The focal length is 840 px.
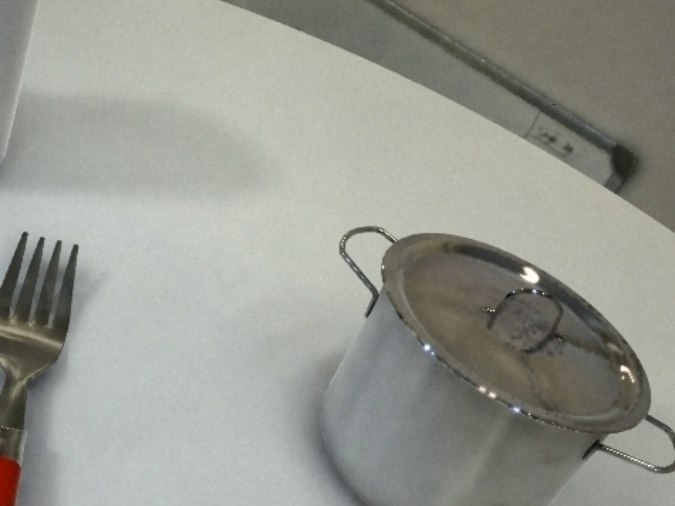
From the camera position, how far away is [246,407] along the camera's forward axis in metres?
0.300

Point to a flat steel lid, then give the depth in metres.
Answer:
[533,367], 0.266 metres

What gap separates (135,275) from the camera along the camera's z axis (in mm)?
338

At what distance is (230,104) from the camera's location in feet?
1.703

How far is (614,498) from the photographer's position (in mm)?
347

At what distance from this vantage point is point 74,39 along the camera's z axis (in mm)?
504

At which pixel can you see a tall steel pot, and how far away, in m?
(455, 465), 0.261 m

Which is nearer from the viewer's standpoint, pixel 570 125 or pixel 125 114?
pixel 125 114

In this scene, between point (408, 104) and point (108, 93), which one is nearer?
point (108, 93)

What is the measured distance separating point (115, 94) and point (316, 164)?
12.0 centimetres

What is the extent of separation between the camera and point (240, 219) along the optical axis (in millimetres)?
409

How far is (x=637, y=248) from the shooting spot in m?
0.603

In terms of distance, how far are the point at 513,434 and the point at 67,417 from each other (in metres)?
0.138

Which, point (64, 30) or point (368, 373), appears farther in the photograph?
point (64, 30)

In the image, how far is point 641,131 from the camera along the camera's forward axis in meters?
1.326

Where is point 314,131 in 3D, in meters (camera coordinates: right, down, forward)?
(-0.015, -0.077, 0.538)

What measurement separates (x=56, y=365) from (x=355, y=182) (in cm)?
25.7

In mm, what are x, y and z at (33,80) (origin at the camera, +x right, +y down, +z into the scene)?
(-159, -90, 439)

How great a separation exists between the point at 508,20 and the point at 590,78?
169mm
